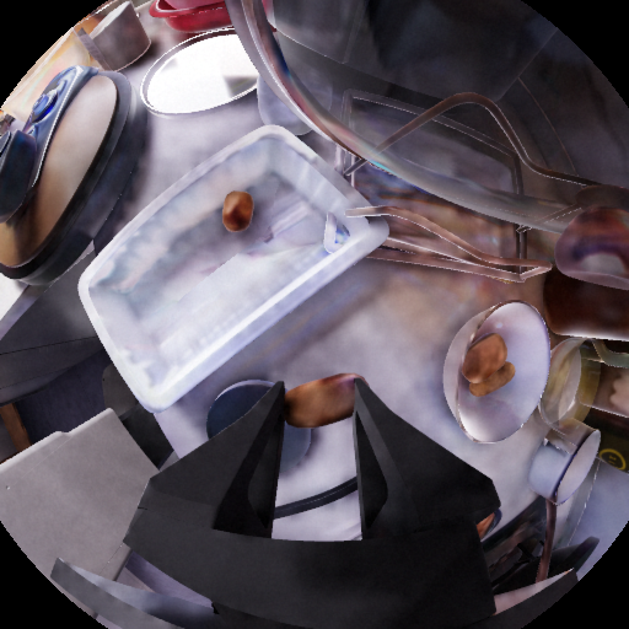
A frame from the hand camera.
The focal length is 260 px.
Ranking pixel (367, 225) and the glass jar seen at (586, 349) by depth, the farther comes out as the glass jar seen at (586, 349).
Between the black ladle seen at (291, 507) and pixel (342, 254), the nearer to the camera turns out to be pixel (342, 254).
Relative to the camera, pixel (262, 198) sits at a depth of 202 mm.
Straight-line distance, the white tray seen at (193, 290) to pixel (367, 225): 148 mm.
In this image, the depth of the white tray seen at (193, 290) is roughly 200 mm.
